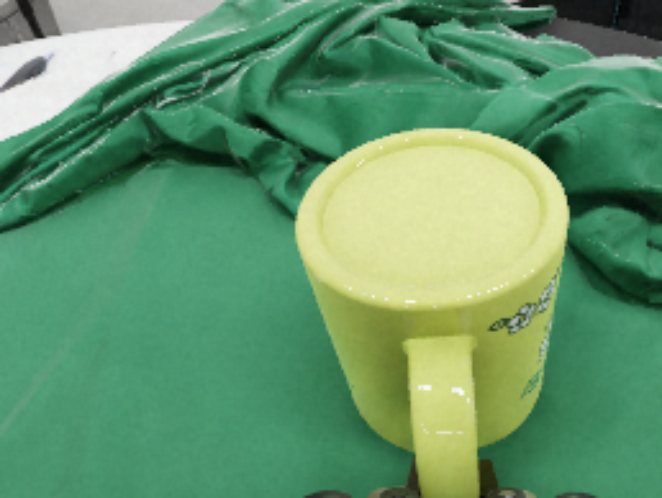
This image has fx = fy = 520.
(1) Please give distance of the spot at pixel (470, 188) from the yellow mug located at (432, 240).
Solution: It comes to 26 mm.
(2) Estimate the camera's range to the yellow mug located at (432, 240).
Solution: It's 145 mm away.
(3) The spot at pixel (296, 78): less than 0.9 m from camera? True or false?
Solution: True
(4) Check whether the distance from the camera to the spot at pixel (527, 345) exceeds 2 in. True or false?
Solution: True
